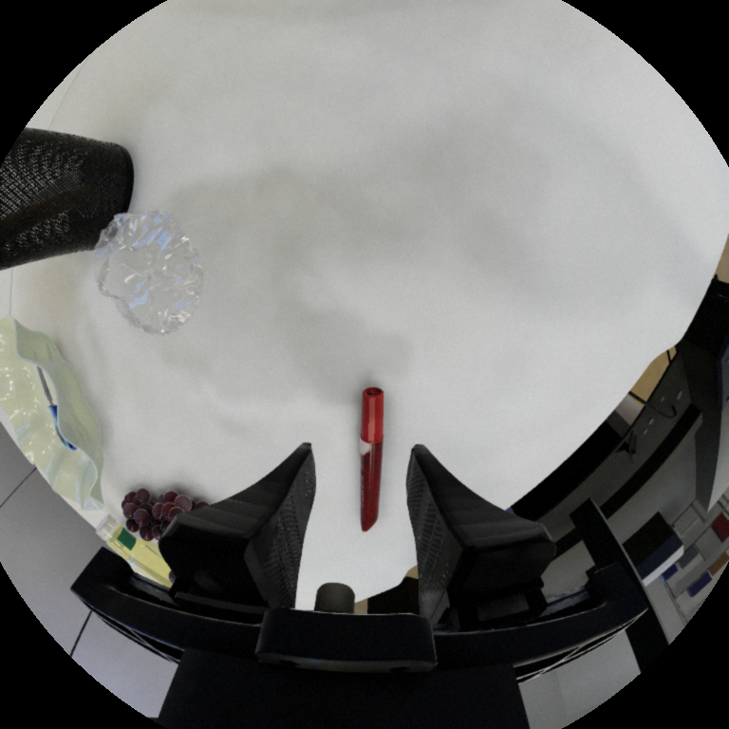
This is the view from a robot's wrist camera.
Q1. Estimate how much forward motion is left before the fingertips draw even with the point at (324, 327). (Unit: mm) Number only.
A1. 53

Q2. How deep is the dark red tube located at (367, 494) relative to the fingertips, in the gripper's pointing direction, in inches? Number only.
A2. 2.1

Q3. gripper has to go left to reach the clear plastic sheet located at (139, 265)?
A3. Yep

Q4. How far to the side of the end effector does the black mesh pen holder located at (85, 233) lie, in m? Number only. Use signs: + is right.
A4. -0.165

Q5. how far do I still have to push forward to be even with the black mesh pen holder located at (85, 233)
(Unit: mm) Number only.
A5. 13

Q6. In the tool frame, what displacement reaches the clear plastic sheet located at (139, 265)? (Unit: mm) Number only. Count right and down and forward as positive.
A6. [-126, -92, 28]

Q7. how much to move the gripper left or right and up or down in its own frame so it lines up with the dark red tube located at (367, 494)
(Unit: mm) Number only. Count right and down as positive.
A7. [2, 65]

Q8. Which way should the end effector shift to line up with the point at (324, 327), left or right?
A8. left

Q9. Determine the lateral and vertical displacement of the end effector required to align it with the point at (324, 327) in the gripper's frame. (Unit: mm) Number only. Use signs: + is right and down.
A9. [-22, -49]

